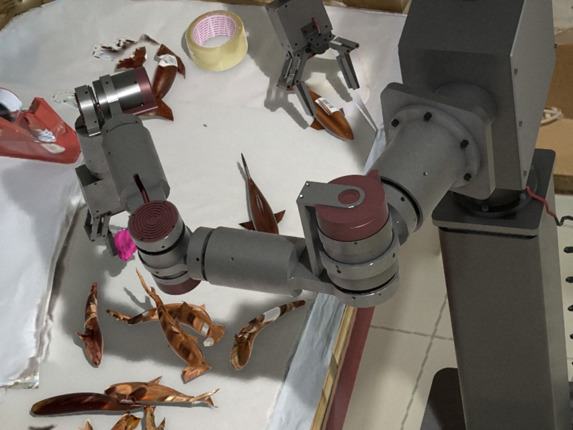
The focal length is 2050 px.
Q: Camera distance of the clear packing tape roll near column 200, row 32?
[1] 3.65m
[2] 16.78m
[3] 35.97m
[4] 7.83m
A: [1] 3.65m
Q: Say how far the hammerhead shark near column 193, row 355 is from pixel column 339, row 267.
[1] 0.06m
[2] 0.12m
[3] 0.55m
[4] 0.26m
A: [3] 0.55m
Q: Camera distance of pixel column 488, row 342?
[1] 1.66m
[2] 6.90m
[3] 3.38m
A: [3] 3.38m
Q: How much further from the lens than pixel column 339, row 267 is the red tape dispenser near column 0, row 107?
[1] 1.32m
[2] 3.28m
[3] 0.84m
[4] 2.08m
A: [3] 0.84m
Q: Measure how far the red tape dispenser near column 0, row 107 and pixel column 284, row 264 are from each other.
[1] 2.31m
[2] 3.63m
[3] 0.94m
[4] 1.47m
A: [3] 0.94m
Q: I'd like the distance from the camera to the hammerhead shark near column 193, row 355.
[1] 3.16m
[2] 6.43m
[3] 1.55m
[4] 0.76m
A: [1] 3.16m
Q: Need the farther of pixel column 217, row 254 and the dark brown wooden shark near column 258, row 223 from the camera.
[1] the dark brown wooden shark near column 258, row 223
[2] pixel column 217, row 254
A: [1] the dark brown wooden shark near column 258, row 223
